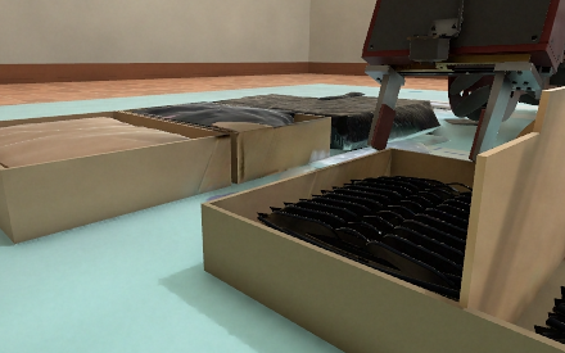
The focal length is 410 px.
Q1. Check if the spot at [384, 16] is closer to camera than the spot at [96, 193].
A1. nope

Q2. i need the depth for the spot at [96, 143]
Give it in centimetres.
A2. 37.8

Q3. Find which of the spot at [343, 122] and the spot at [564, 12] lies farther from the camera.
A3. spot at [343, 122]

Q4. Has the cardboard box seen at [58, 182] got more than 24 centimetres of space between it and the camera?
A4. yep

